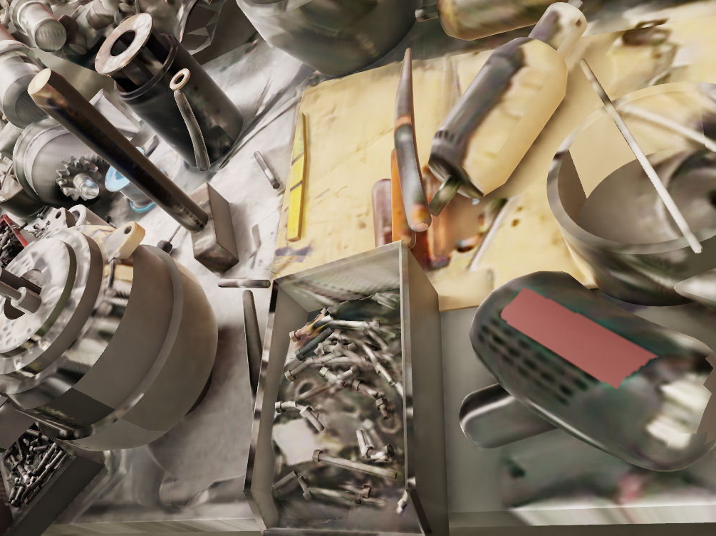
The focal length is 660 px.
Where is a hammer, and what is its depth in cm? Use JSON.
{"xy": [210, 211], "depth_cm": 58.2}
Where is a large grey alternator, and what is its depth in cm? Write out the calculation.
Pixel: (110, 367)
Endpoints: (86, 224), (89, 450)
Size in pixels = √((89 - 86)² + (450 - 224)²) = 226 px
True size ≈ 15.6 cm
Depth = focal length × true size / size in pixels = 660 × 15.6 / 226 = 45.6 cm
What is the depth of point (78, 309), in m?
0.409
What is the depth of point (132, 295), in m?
0.423
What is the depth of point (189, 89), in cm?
61.1
